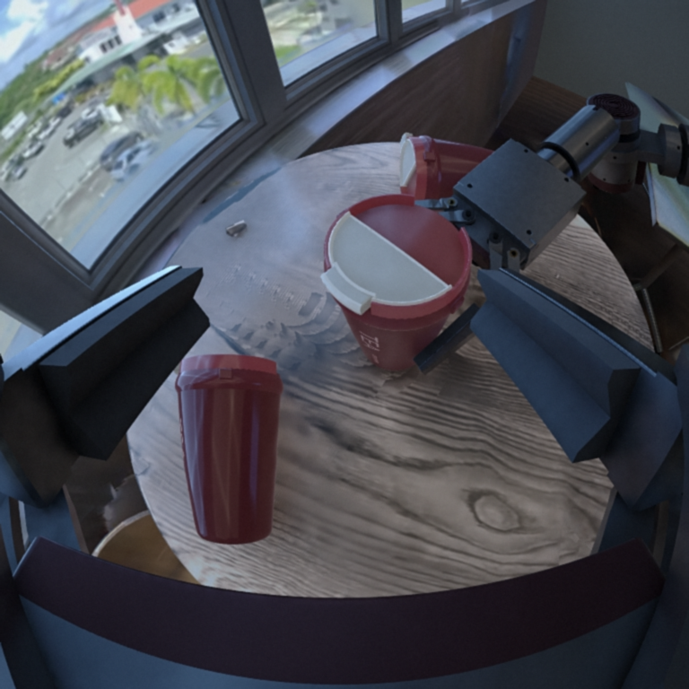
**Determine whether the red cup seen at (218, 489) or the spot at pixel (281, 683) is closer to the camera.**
The spot at pixel (281, 683) is in front.

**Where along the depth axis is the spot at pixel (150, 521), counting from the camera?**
It's roughly 16.8 inches from the lens.

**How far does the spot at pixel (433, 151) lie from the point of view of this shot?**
11.1 inches from the camera.

